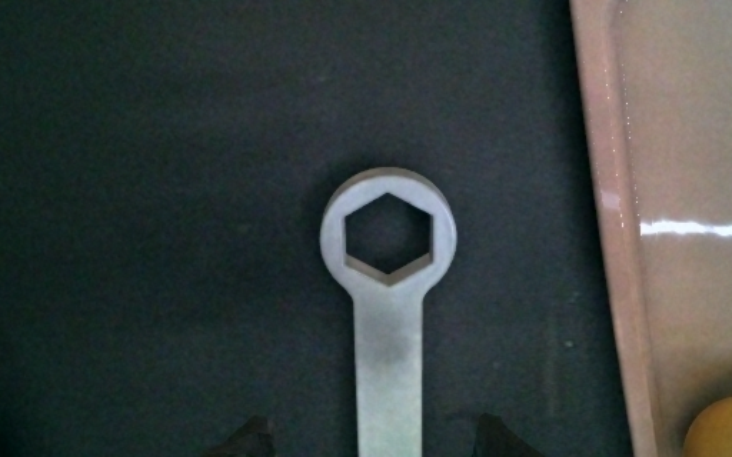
1. Looking down the gripper's axis, how far ahead of the tips is the spot at (584, 313), in mm?
40
2. Find the offset of the spot at (236, 86) from the fingertip point, expressed in the gripper frame. [mm] Use signs: + is right and up and forward.
[-36, 80, 40]
3. What move in the gripper's own frame would carry the fingertips to the spot at (130, 182), in mm? Use signs: + is right and up and forward.
[-68, 54, 41]
4. in gripper frame, up/down to the spot at (584, 313), in mm? Count up as positive.
13
